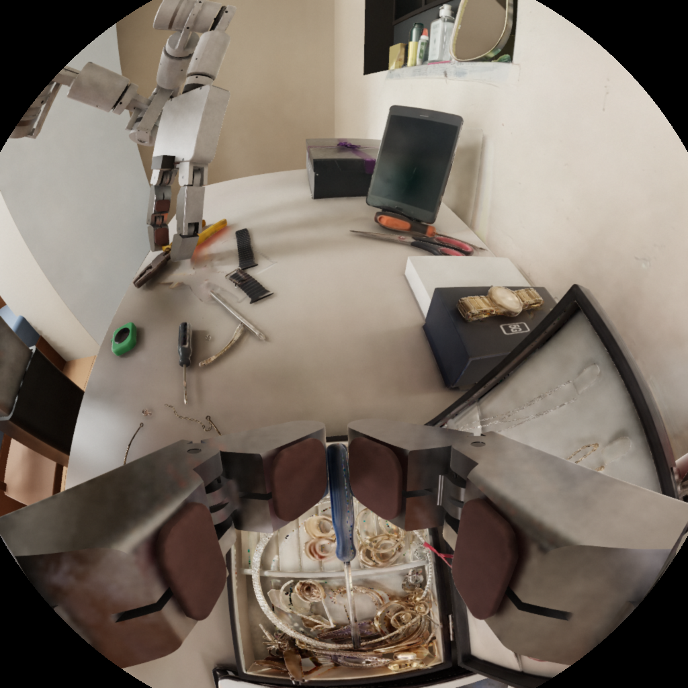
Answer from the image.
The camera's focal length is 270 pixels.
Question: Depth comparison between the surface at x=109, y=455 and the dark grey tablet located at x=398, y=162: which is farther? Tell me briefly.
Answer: The dark grey tablet located at x=398, y=162, by depth.

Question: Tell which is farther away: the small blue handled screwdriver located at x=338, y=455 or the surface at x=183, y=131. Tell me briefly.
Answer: The more distant is the surface at x=183, y=131.

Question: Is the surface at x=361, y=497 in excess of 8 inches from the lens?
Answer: no

